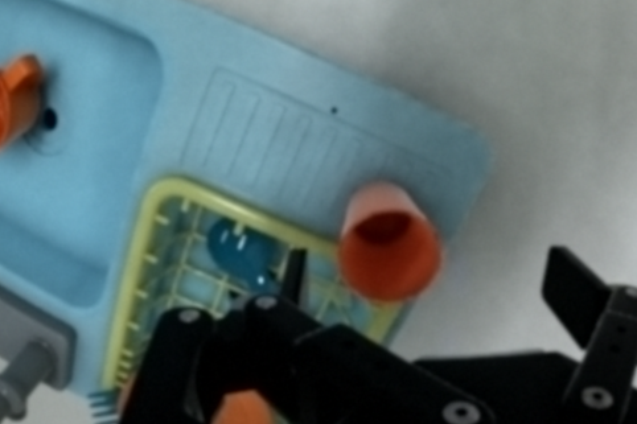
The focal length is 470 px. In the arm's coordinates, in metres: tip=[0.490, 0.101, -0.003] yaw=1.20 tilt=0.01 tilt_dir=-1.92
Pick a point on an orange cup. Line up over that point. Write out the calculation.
Orange cup: at (401, 270)
Where the gripper would land: (405, 205)
Error right in the image ≈ -0.005 m
Error up in the image ≈ -0.020 m
Image right, in the arm's axes = (cos(yaw), sin(yaw)) = (cos(1.20), sin(1.20)) = (0.362, 0.932)
Image up, in the arm's axes = (-sin(yaw), cos(yaw)) = (-0.932, 0.362)
Move = error right * image right + error up * image up = -0.005 * (0.362, 0.932) + (-0.020) * (-0.932, 0.362) = (0.017, -0.012) m
Target = tip + move = (0.490, 0.101) + (0.017, -0.012) = (0.507, 0.089) m
Length of the move = sqrt(0.017^2 + (-0.012)^2) = 0.021 m
Already lined up (within 0.02 m)? 0.021 >= 0.02, so no
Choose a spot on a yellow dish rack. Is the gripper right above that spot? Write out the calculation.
Yellow dish rack: at (243, 214)
Where the gripper would land: (405, 205)
Error right in the image ≈ -0.080 m
Error up in the image ≈ -0.006 m
Image right, in the arm's axes = (cos(yaw), sin(yaw)) = (cos(1.20), sin(1.20)) = (0.362, 0.932)
Image up, in the arm's axes = (-sin(yaw), cos(yaw)) = (-0.932, 0.362)
Move = error right * image right + error up * image up = -0.080 * (0.362, 0.932) + (-0.006) * (-0.932, 0.362) = (-0.023, -0.077) m
Target = tip + move = (0.490, 0.101) + (-0.023, -0.077) = (0.467, 0.024) m
Length of the move = sqrt((-0.023)^2 + (-0.077)^2) = 0.080 m
Lined up (within 0.02 m)? 0.080 >= 0.02, so no
